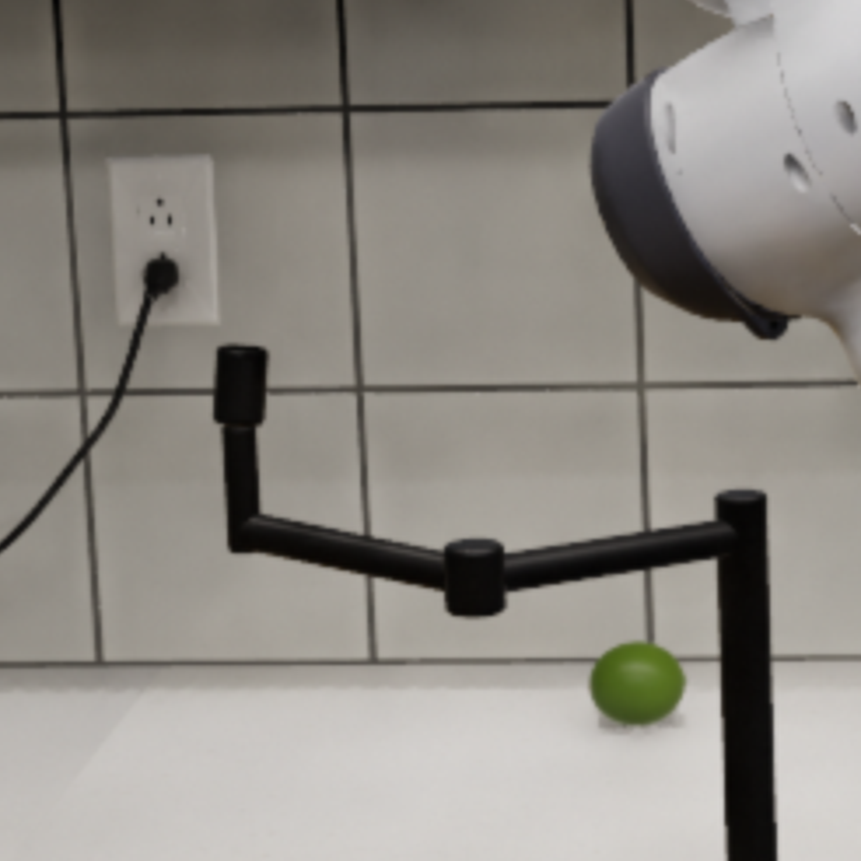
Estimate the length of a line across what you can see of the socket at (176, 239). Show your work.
Real span ≈ 7.5 cm
Edges: (112, 244), (216, 237)
Span in the image = √((216 − 112)² + (244 − 237)²) = 104 px
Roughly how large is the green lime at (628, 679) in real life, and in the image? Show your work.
Real span ≈ 6.3 cm
Edges: (595, 663), (678, 705)
Span in the image = √((678 − 595)² + (705 − 663)²) = 93 px
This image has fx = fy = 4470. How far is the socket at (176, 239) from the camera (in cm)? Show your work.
Distance = focal length × real span ÷ span in the image = 4470 × 7.5 ÷ 104 = 322.4 cm
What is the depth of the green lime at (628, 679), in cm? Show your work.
Distance = focal length × real span ÷ span in the image = 4470 × 6.3 ÷ 93 = 302.8 cm
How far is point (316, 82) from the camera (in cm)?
314.7
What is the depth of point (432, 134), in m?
3.149
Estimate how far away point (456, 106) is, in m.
3.144
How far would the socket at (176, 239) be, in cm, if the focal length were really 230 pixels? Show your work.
Distance = focal length × real span ÷ span in the image = 230 × 7.5 ÷ 104 = 16.6 cm
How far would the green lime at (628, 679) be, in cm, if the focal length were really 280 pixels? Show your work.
Distance = focal length × real span ÷ span in the image = 280 × 6.3 ÷ 93 = 19.0 cm
